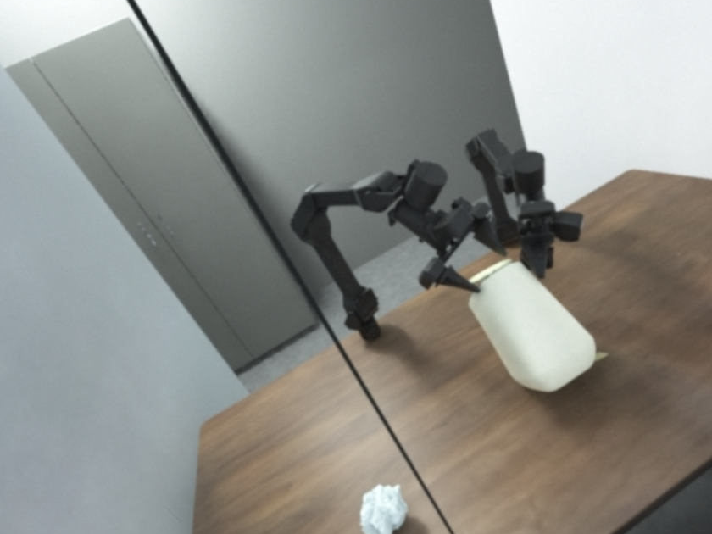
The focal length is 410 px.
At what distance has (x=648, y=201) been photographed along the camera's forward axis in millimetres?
1058

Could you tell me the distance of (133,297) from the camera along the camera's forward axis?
3.815 ft

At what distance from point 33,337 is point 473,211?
2.523 ft

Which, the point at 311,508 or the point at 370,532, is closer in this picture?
the point at 370,532

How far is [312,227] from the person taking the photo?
94.1 centimetres

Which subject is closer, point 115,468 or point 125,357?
point 115,468

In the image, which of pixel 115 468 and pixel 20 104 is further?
pixel 20 104

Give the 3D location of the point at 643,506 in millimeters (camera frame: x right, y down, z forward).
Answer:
(378, 313, 510)

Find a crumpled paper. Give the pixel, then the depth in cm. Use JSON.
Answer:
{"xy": [386, 508], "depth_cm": 60.6}

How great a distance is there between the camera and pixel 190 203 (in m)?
2.29

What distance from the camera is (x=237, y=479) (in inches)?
34.79

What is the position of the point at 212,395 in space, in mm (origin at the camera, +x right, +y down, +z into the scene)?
(-434, 396, 1311)

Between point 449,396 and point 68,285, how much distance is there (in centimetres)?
81.0

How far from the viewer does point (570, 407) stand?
0.67 meters

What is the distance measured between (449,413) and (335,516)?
269 mm

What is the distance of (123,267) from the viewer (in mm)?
1205

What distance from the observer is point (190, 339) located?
139.4 centimetres

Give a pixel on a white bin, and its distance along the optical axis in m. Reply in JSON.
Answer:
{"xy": [526, 342], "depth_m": 0.661}

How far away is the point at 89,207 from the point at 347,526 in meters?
1.07
